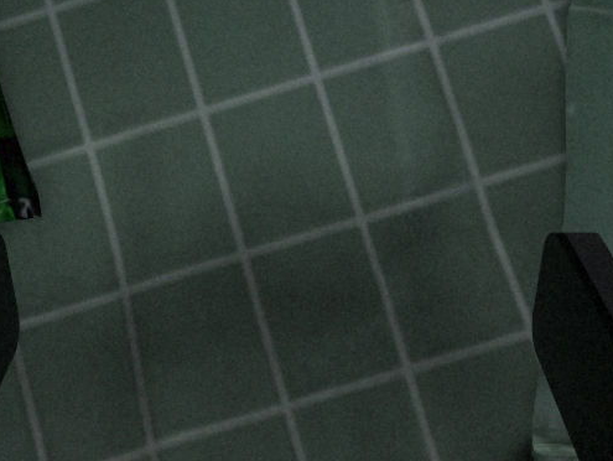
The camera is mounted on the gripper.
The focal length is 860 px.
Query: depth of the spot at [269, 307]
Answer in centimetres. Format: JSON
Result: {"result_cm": 26.2}
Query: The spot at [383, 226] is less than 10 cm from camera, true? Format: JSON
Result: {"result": false}
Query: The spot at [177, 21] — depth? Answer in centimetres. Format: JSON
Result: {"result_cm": 27.7}
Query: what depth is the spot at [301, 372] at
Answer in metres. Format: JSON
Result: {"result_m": 0.259}
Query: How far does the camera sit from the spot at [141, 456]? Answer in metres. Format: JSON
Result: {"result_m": 0.255}
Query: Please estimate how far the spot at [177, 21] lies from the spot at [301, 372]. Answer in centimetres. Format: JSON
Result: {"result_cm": 11.8}
